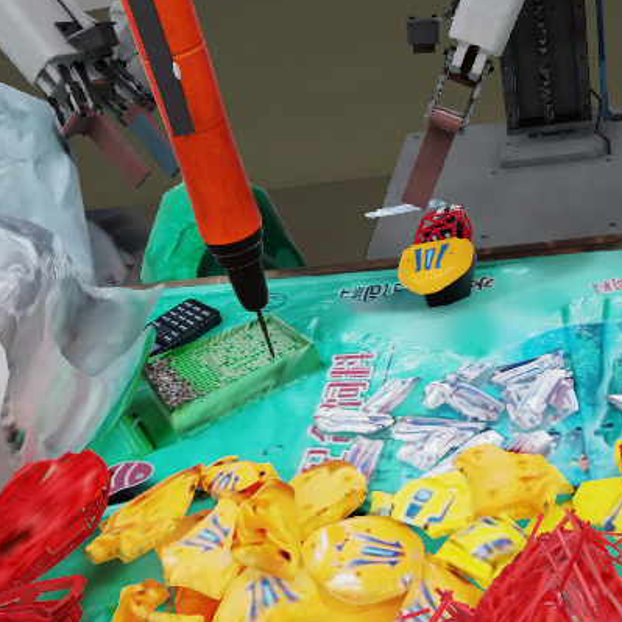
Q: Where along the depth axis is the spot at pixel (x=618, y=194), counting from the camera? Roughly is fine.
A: About 1.4m.
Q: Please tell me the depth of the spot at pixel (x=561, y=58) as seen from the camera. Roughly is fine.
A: It's roughly 1.5m from the lens.
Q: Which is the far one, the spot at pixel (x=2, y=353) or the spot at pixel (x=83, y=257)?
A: The farther one is the spot at pixel (x=83, y=257).
